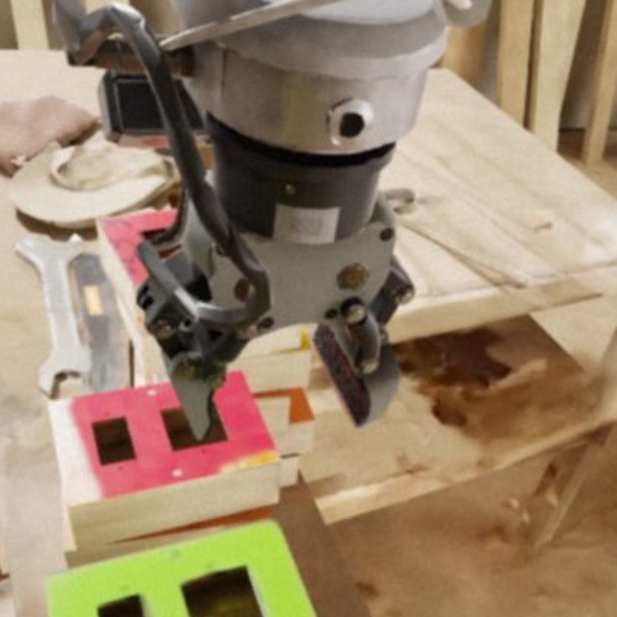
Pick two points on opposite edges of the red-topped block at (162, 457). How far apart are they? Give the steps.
Real size ~ 11.1 cm
Opposite edges: (61, 476), (272, 438)
Apparent size = sqrt((272 - 61)**2 + (476 - 438)**2) = 214 px
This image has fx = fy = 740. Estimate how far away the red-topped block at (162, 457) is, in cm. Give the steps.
Distance = focal length * real size / apparent size = 740 * 11.1 / 214 = 38.4 cm
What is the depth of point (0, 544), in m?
0.894
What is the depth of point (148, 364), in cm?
49.4
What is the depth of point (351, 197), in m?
0.241
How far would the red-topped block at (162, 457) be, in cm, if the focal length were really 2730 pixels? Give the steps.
Distance = focal length * real size / apparent size = 2730 * 11.1 / 214 = 141.6 cm
